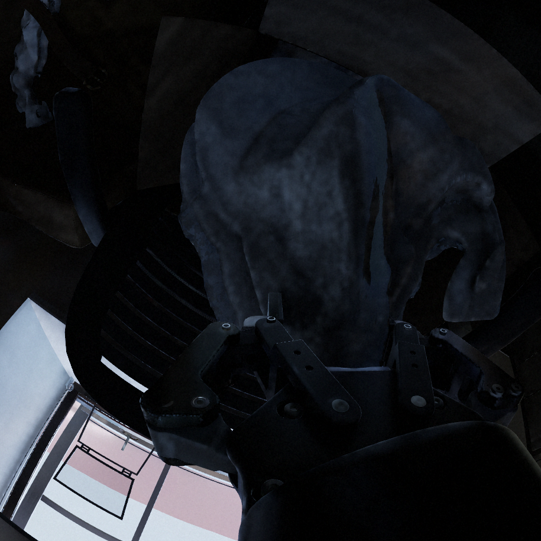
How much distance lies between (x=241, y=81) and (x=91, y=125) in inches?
6.42

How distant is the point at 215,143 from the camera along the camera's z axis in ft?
0.604

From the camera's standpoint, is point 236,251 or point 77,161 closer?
point 236,251

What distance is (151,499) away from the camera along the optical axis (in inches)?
27.24

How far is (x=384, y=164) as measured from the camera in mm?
109

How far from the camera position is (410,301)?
0.347 m

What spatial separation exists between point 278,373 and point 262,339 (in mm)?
18

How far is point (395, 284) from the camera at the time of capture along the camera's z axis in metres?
0.165

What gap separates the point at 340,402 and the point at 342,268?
2.50 inches

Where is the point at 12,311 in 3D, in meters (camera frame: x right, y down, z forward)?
(-0.508, 0.076, 0.385)

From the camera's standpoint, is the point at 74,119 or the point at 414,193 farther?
the point at 74,119

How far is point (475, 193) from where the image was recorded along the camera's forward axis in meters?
0.167

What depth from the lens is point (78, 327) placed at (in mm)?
272

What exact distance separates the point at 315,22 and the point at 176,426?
0.329 metres

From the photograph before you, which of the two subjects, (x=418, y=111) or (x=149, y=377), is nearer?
(x=418, y=111)

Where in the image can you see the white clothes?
[36, 116]

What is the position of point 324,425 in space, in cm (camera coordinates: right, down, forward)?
(1.5, 4.1, 6.6)

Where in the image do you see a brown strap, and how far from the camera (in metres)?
(73,57), 0.355 metres

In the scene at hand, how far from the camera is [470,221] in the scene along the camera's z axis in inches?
7.00
